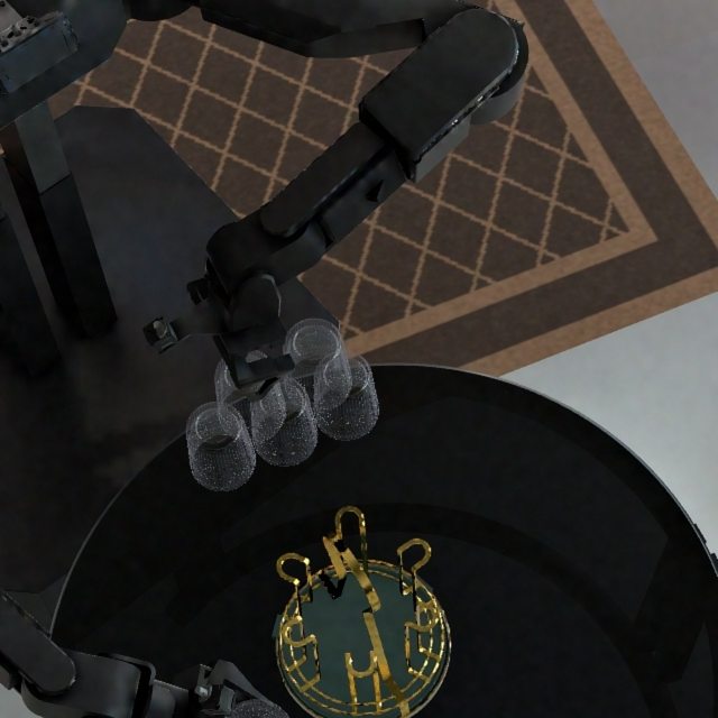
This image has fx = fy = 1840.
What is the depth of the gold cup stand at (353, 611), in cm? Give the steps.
Actual span ≈ 18.4 cm
Edges: (283, 611), (443, 611)
Span in the image = 443 − 283 = 160 px
Depth = focal length × actual span ÷ span in the image = 1840 × 18.4 ÷ 160 = 211.6 cm
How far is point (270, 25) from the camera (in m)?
1.88
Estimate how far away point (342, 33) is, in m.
1.86
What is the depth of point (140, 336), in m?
2.53
